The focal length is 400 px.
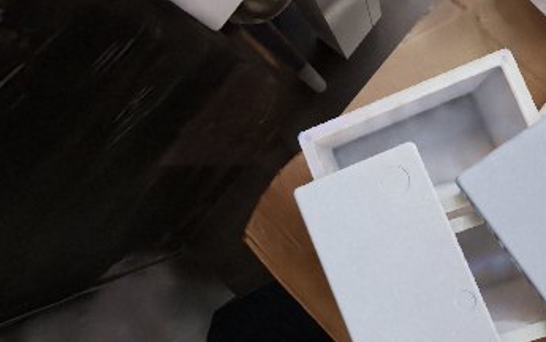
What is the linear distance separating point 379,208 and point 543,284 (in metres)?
0.179

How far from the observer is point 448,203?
0.417 meters

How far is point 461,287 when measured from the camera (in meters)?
0.393

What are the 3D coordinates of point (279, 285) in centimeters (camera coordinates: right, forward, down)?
(3.0, 119.4, 33.7)

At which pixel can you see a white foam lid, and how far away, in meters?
[530,184], 0.373 meters

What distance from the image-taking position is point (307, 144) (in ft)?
1.510

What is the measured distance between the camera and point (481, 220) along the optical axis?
0.407 metres

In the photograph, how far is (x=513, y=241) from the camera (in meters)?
0.379

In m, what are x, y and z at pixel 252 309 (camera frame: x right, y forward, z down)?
(-0.049, 1.223, 0.411)

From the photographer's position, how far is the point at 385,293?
1.363ft

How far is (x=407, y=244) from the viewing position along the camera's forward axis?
408mm

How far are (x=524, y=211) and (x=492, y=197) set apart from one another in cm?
3.3

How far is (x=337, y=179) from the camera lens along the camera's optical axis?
0.429m

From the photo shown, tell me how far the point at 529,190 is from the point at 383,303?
191 millimetres
